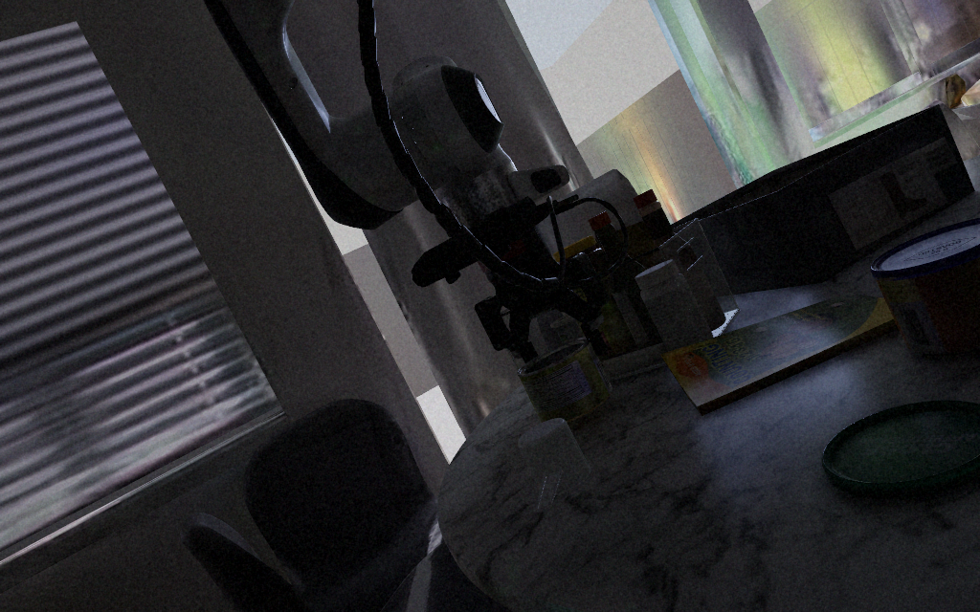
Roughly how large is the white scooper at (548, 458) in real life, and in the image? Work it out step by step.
Real span ~ 6.0 cm
Edges: (532, 427), (565, 492)
Span in pixels = sqrt((565 - 532)**2 + (492 - 427)**2) = 73 px
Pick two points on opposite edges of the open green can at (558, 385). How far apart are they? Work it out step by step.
Real span ~ 8.3 cm
Edges: (530, 400), (602, 364)
Span in pixels = sqrt((602 - 530)**2 + (400 - 364)**2) = 80 px
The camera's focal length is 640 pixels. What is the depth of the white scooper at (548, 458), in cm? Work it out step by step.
Distance = focal length * real span / span in pixels = 640 * 6.0 / 73 = 52.6 cm
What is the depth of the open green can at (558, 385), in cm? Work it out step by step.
Distance = focal length * real span / span in pixels = 640 * 8.3 / 80 = 66.4 cm
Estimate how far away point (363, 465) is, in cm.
167.1
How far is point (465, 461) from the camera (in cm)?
73.3
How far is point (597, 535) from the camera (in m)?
0.42
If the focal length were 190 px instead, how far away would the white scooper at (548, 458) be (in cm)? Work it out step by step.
Distance = focal length * real span / span in pixels = 190 * 6.0 / 73 = 15.6 cm
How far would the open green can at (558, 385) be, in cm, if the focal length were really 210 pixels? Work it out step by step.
Distance = focal length * real span / span in pixels = 210 * 8.3 / 80 = 21.8 cm
